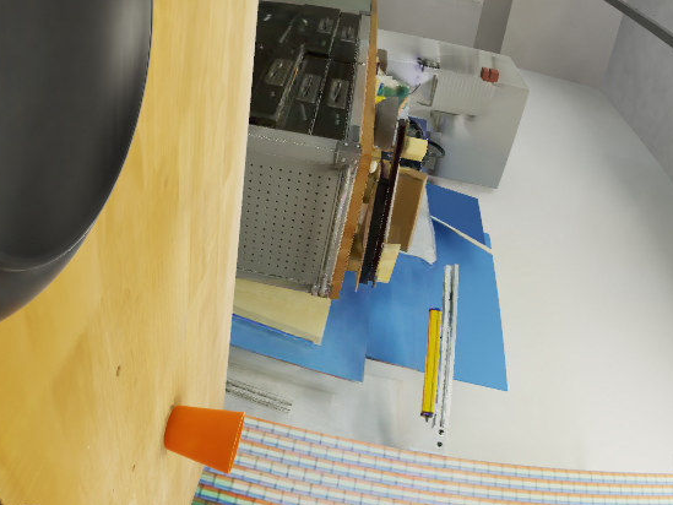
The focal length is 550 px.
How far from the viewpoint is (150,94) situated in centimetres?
33.1

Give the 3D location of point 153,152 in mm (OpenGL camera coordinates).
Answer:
(-128, 70, -364)

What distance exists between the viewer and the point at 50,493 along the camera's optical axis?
0.285 m

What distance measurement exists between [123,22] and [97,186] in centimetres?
4.5

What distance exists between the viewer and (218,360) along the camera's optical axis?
0.919m

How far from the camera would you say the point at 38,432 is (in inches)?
10.12

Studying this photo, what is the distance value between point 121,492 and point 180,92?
0.365m

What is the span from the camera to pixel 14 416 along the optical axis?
0.226m

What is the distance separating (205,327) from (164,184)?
352 mm

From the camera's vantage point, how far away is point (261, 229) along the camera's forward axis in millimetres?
1499

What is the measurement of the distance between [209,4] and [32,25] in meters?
0.375

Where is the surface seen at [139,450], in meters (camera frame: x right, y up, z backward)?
(-0.185, -0.198, -0.487)

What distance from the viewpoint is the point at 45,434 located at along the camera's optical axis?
267 millimetres

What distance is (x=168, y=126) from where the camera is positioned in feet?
1.263

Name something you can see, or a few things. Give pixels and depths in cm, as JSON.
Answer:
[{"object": "orange cup", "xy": [185, 436], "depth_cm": 58.0}]
